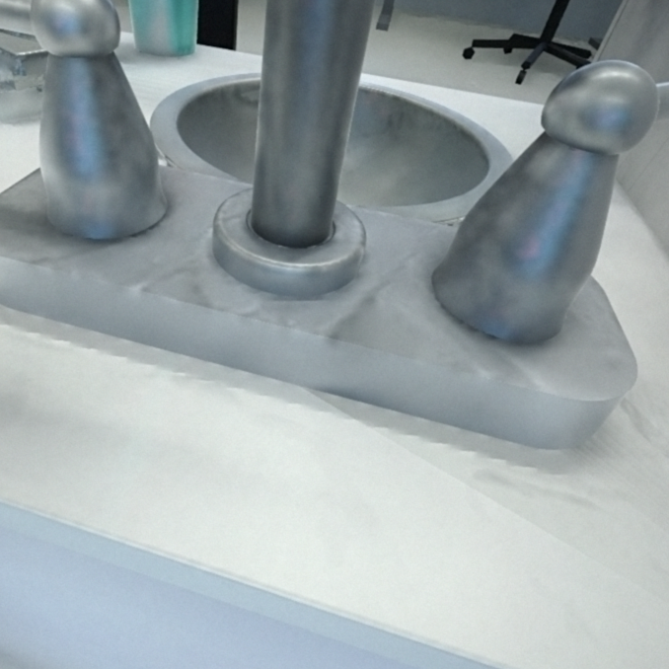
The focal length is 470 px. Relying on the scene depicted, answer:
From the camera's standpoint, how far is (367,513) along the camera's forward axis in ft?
0.293

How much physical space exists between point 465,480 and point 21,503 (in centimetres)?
8.1

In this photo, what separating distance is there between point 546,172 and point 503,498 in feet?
0.202

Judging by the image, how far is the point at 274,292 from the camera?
10.2 cm

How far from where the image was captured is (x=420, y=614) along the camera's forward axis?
0.080 meters

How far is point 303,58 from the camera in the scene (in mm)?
77

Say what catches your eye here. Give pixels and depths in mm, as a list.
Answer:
- teal container [164, 12]: 241 mm
- faucet handle [111, 142]: 93 mm

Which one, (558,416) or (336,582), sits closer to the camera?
(336,582)

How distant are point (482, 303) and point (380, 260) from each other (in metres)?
0.028

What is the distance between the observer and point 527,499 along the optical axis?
0.324 feet

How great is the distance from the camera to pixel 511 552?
0.298ft

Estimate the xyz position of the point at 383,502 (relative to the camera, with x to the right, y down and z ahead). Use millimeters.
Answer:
(8, 30, 92)

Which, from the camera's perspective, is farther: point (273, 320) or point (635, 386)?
point (635, 386)

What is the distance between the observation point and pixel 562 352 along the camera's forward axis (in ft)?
0.351

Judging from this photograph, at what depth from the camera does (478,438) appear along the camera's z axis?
0.106 meters

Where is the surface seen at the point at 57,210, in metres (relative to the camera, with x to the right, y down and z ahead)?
(-0.066, -0.030, 0.101)

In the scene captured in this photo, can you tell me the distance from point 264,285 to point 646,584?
0.086 m

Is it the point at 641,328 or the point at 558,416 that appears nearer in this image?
the point at 558,416
